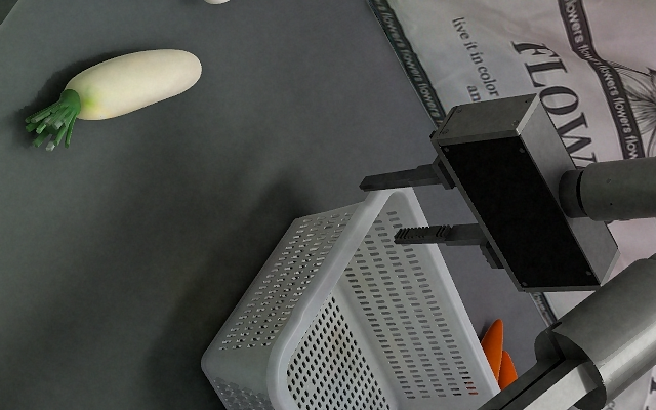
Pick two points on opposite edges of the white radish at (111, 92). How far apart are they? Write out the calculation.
Actual span ≈ 4.1 cm
Endpoints: (97, 64), (122, 114)
Span in the image = √((122 - 97)² + (114 - 64)²) = 56 px
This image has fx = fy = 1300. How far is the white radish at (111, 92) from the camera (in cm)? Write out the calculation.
Depth = focal length · actual span / span in the image = 1300 · 4.1 / 56 = 95.2 cm
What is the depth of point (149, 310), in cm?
102.8
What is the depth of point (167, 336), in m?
1.046
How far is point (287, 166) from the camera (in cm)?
117.7
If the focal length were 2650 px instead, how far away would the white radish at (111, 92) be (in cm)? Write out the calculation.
Depth = focal length · actual span / span in the image = 2650 · 4.1 / 56 = 194.0 cm
